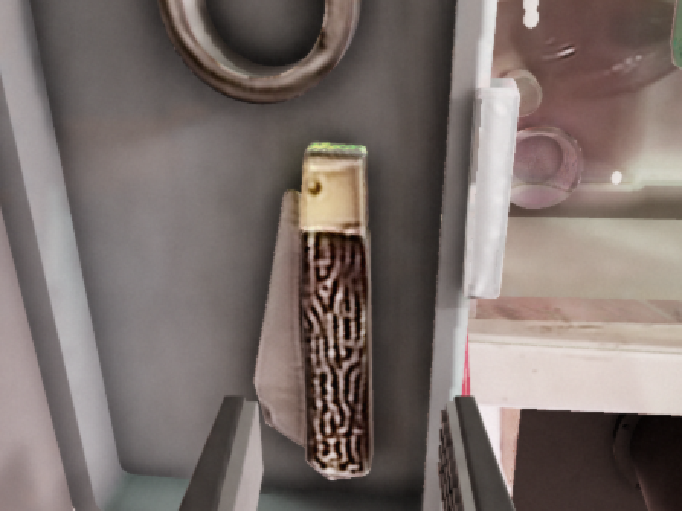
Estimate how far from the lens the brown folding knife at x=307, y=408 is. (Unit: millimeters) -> about 209 millimeters
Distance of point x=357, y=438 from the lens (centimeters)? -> about 21.1 centimeters
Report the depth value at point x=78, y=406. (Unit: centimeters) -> about 21.3 centimeters
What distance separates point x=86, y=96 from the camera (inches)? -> about 7.5 inches
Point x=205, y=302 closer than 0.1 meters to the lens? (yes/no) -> no
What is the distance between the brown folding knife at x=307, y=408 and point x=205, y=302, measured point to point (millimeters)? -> about 42 millimeters
